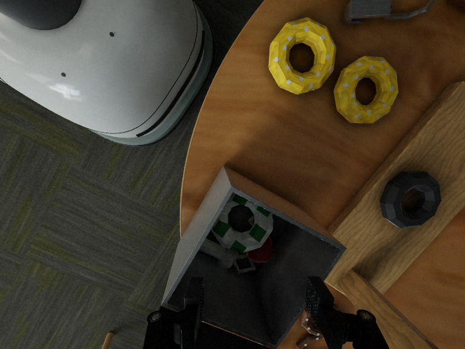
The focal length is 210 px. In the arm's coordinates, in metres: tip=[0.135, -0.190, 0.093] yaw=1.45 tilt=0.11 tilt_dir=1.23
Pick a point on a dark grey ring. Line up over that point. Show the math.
Dark grey ring: pixel (428, 190)
Going straight down, the gripper lands at: (242, 246)
Offset right in the picture ~ 0.172 m
Offset up in the picture ~ 0.040 m
Picture right, in the arm's axes = (cos(yaw), sin(yaw)) = (cos(1.45), sin(1.45)) = (0.121, 0.993)
Picture up, in the arm's axes = (-sin(yaw), cos(yaw)) = (-0.993, 0.121)
Move = offset right * picture right + offset up * picture up = 0.172 * (0.121, 0.993) + 0.040 * (-0.993, 0.121) = (-0.019, 0.176) m
New position = tip + move = (0.135, -0.190) + (-0.019, 0.176) = (0.116, -0.014) m
Distance to move = sqrt((-0.019)**2 + 0.176**2) = 0.177 m
Lined up to begin with (within 0.02 m)? 0.177 >= 0.02, so no
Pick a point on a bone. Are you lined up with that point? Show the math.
Bone: pixel (223, 255)
Going straight down, the gripper lands at: (242, 246)
Offset right in the picture ~ -0.015 m
Offset up in the picture ~ -0.018 m
Picture right, in the arm's axes = (cos(yaw), sin(yaw)) = (cos(1.45), sin(1.45)) = (0.121, 0.993)
Picture up, in the arm's axes = (-sin(yaw), cos(yaw)) = (-0.993, 0.121)
Move = offset right * picture right + offset up * picture up = -0.015 * (0.121, 0.993) + (-0.018) * (-0.993, 0.121) = (0.016, -0.017) m
New position = tip + move = (0.135, -0.190) + (0.016, -0.017) = (0.151, -0.207) m
Distance to move = sqrt(0.016**2 + (-0.017)**2) = 0.023 m
Lined up (within 0.02 m)? 0.023 >= 0.02, so no
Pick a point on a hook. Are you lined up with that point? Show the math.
Hook: pixel (352, 15)
Going straight down, the gripper lands at: (242, 246)
Offset right in the picture ~ 0.090 m
Offset up in the picture ~ 0.183 m
Picture right, in the arm's axes = (cos(yaw), sin(yaw)) = (cos(1.45), sin(1.45)) = (0.121, 0.993)
Picture up, in the arm's axes = (-sin(yaw), cos(yaw)) = (-0.993, 0.121)
Move = offset right * picture right + offset up * picture up = 0.090 * (0.121, 0.993) + 0.183 * (-0.993, 0.121) = (-0.171, 0.112) m
New position = tip + move = (0.135, -0.190) + (-0.171, 0.112) = (-0.036, -0.078) m
Distance to move = sqrt((-0.171)**2 + 0.112**2) = 0.204 m
Lined up (within 0.02 m)? 0.204 >= 0.02, so no
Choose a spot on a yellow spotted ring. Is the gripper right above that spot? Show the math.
Yellow spotted ring: pixel (308, 80)
Going straight down, the gripper lands at: (242, 246)
Offset right in the picture ~ 0.056 m
Offset up in the picture ~ 0.134 m
Picture right, in the arm's axes = (cos(yaw), sin(yaw)) = (cos(1.45), sin(1.45)) = (0.121, 0.993)
Picture up, in the arm's axes = (-sin(yaw), cos(yaw)) = (-0.993, 0.121)
Move = offset right * picture right + offset up * picture up = 0.056 * (0.121, 0.993) + 0.134 * (-0.993, 0.121) = (-0.126, 0.072) m
New position = tip + move = (0.135, -0.190) + (-0.126, 0.072) = (0.009, -0.118) m
Distance to move = sqrt((-0.126)**2 + 0.072**2) = 0.145 m
Lined up (within 0.02 m)? 0.145 >= 0.02, so no
